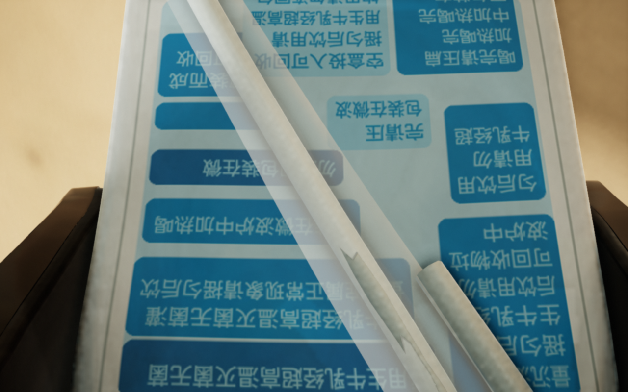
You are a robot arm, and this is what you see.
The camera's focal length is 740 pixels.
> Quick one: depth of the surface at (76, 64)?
22.4 centimeters
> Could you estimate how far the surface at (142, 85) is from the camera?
10.1 centimeters
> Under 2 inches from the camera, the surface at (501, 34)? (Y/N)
N
